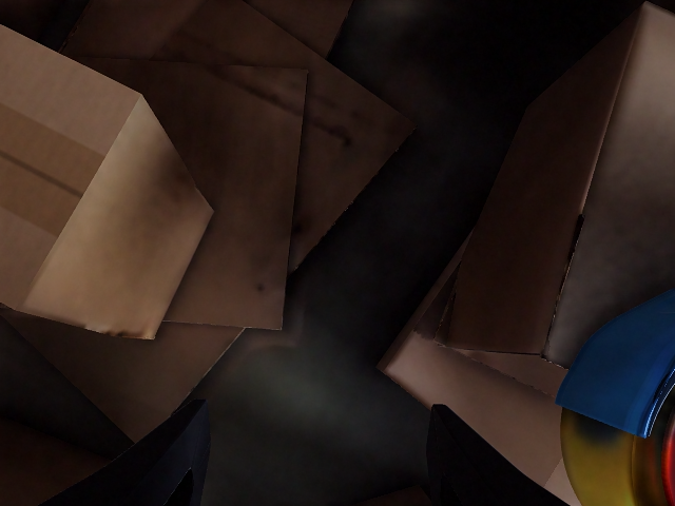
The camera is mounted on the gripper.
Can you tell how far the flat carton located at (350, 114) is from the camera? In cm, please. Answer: 49.1 centimetres.
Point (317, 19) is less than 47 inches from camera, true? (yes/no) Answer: Yes.
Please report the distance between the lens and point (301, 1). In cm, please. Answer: 52.9 centimetres.
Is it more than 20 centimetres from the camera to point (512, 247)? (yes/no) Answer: Yes.
